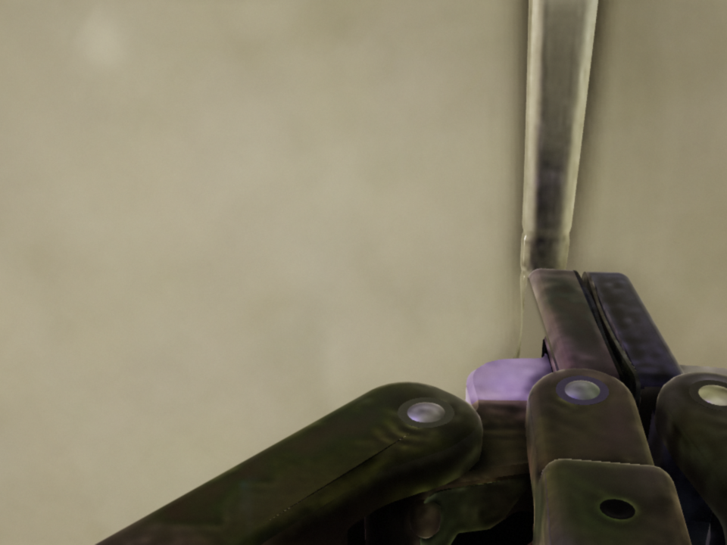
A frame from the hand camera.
Query: With 0.05 m more along my pointing direction, would I still be short of point <8, 325>?
a: No b: Yes
Result: a
Query: With 0.02 m more along my pointing direction, would I still be short of point <185, 256>?
a: Yes b: No
Result: a
Query: With 0.09 m more along my pointing direction, would I still be short of point <325, 247>?
a: No b: Yes
Result: a
